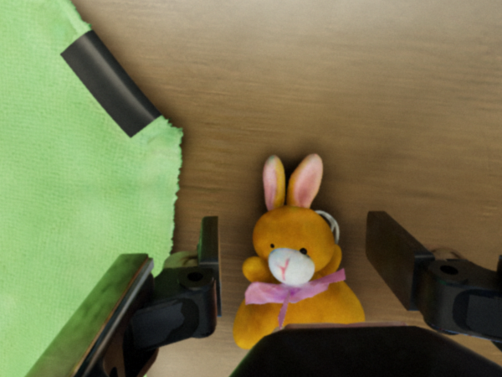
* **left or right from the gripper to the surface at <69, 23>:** Left
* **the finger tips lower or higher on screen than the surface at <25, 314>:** Higher
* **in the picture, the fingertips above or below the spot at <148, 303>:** Above
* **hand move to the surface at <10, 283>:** Left: 0.139 m; down: 0.037 m; forward: 0.016 m
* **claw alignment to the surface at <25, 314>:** Left: 0.131 m; down: 0.053 m
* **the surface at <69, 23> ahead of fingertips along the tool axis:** 0.016 m
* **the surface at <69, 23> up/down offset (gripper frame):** Up: 0.090 m
